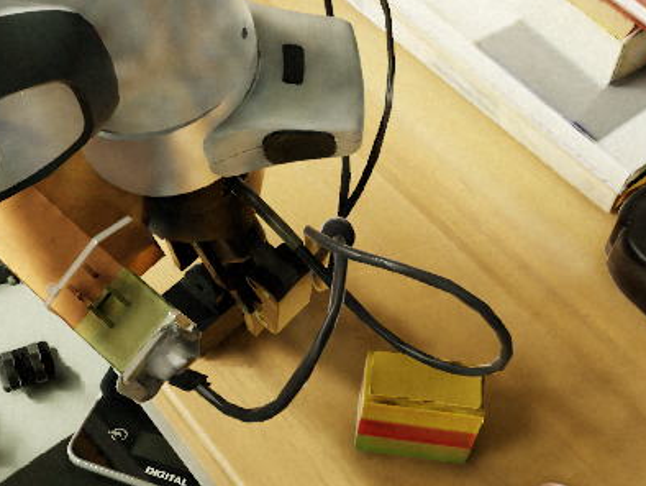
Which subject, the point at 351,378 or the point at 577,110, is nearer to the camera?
the point at 351,378

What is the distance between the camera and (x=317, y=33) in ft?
1.43

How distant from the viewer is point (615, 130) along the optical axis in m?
0.65

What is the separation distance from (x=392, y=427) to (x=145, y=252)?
0.641 ft

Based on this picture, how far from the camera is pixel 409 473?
564mm

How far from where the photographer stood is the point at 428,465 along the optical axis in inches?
22.34

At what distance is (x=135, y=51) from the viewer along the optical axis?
0.34 meters

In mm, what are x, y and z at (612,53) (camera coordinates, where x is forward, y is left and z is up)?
(663, -192, 126)

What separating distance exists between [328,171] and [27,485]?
297 mm

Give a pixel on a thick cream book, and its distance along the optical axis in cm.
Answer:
(571, 23), 68.1 cm

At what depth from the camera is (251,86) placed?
0.41m

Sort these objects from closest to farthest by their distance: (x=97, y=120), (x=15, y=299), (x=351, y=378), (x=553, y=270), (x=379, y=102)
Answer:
(x=97, y=120)
(x=351, y=378)
(x=553, y=270)
(x=379, y=102)
(x=15, y=299)

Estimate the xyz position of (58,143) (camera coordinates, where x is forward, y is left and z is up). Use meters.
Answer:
(0.342, 0.092, 0.034)

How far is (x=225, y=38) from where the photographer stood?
0.38 meters

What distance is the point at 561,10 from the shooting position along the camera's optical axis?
0.68 meters

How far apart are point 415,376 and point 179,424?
151mm

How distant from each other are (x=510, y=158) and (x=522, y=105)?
0.04m

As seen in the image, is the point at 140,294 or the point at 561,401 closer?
the point at 140,294

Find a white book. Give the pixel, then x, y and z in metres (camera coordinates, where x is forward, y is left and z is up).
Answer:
(487, 30), at (0.703, -0.116, 0.150)
